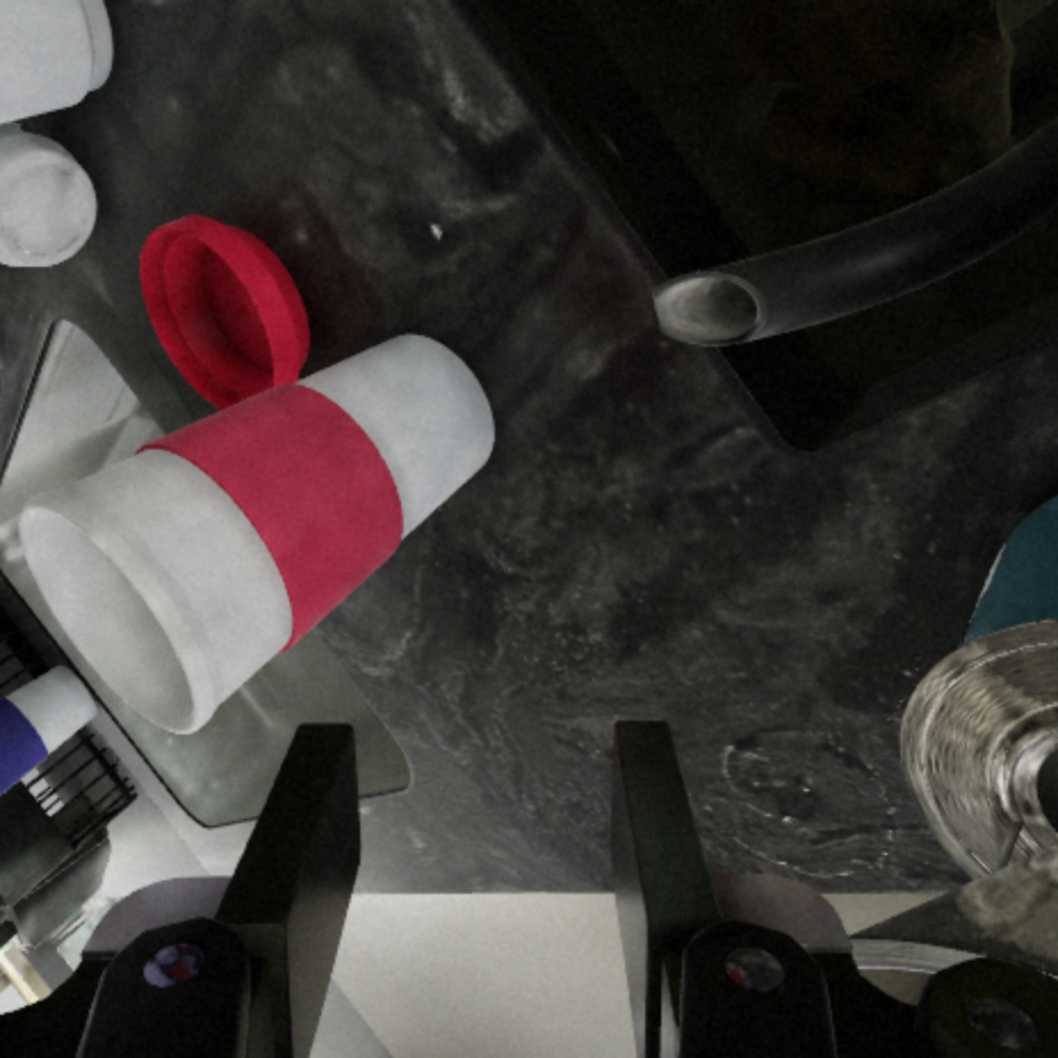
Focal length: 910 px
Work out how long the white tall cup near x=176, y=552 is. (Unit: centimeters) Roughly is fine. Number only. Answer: 17
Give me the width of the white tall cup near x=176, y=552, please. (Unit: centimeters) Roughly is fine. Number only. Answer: 8
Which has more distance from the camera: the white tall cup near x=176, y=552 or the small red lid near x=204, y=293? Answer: small red lid
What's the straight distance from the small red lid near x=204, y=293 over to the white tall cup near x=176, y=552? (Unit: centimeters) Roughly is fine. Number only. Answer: 23
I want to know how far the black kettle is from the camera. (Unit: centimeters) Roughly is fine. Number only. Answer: 13
